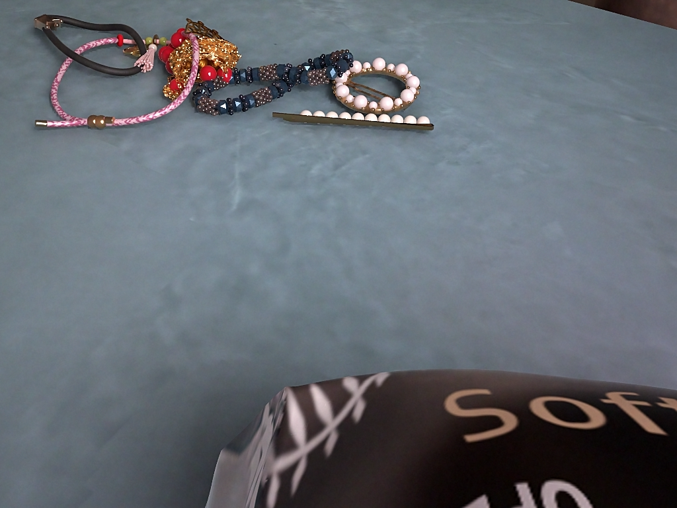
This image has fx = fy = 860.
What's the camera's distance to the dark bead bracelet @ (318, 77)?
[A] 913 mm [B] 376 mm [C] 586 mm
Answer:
B
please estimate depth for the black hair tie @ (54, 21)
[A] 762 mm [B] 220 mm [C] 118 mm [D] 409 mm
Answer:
D
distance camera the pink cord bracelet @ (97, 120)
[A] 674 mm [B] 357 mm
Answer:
B
